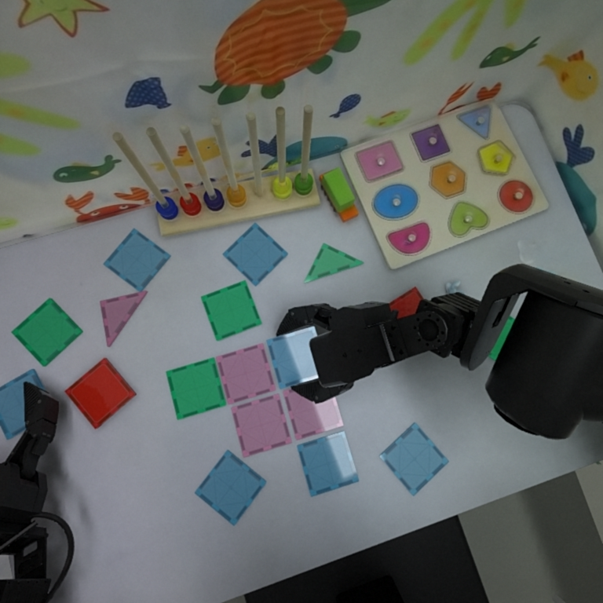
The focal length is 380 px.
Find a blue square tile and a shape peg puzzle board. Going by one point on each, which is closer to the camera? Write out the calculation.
Blue square tile: pixel (323, 456), depth ≈ 57.1 cm
Shape peg puzzle board: pixel (431, 210), depth ≈ 63.7 cm
Comparison: 57.1 < 63.7
Closer: blue square tile
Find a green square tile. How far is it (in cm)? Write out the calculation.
Pixel: (194, 378)
Opposite edges: (171, 395), (220, 381)
Size in pixels = √((220 − 171)² + (395 − 381)²) = 51 px
Real size ≈ 7.6 cm
Distance = focal length × real size / size in pixels = 380 × 7.6 / 51 = 56.6 cm
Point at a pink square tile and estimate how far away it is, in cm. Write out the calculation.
Pixel: (239, 376)
Opposite edges: (238, 350), (252, 397)
Size in pixels = √((252 − 238)² + (397 − 350)²) = 49 px
Real size ≈ 7.4 cm
Distance = focal length × real size / size in pixels = 380 × 7.4 / 49 = 57.4 cm
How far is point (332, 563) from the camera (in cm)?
95.5
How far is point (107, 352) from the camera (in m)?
0.589
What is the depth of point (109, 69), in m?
0.354
